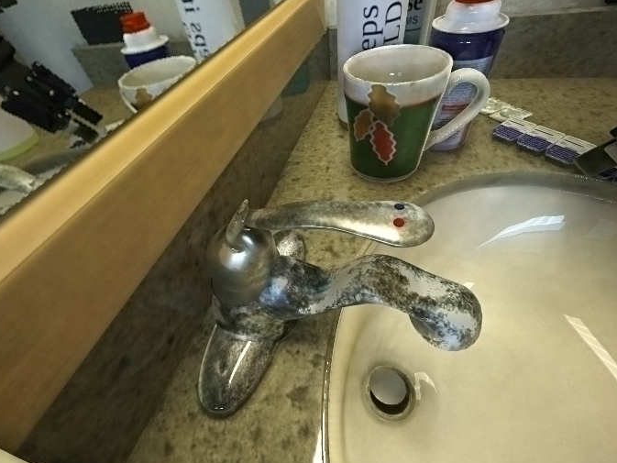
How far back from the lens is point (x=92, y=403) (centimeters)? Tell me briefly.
The photo places point (x=92, y=403) at a depth of 13.7 centimetres.
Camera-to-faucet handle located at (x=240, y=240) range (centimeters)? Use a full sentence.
The depth of the faucet handle located at (x=240, y=240) is 14.9 centimetres.
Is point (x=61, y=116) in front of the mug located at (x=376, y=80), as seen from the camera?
yes
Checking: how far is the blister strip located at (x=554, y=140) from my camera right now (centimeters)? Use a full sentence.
Looking through the camera, the blister strip located at (x=554, y=140) is about 31.7 centimetres away.
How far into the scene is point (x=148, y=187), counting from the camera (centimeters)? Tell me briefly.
The camera is separated from point (x=148, y=187) by 15.3 centimetres.
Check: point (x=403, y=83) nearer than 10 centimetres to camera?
no
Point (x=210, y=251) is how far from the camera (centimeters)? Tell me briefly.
Measured from the camera, point (x=210, y=251) is 16.3 centimetres away.
